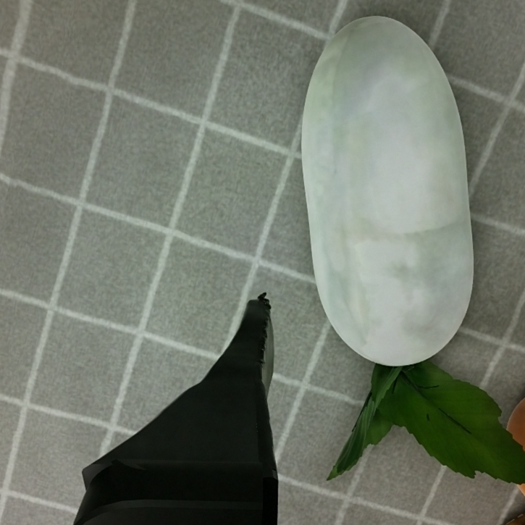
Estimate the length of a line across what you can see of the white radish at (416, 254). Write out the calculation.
True size ≈ 15.4 cm
Endpoints: (399, 21), (432, 456)
Size in the image = sqrt((432 - 399)^2 + (456 - 21)^2) = 436 px
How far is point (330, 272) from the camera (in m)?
0.15
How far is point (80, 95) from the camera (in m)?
0.18
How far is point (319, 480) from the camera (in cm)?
21.1
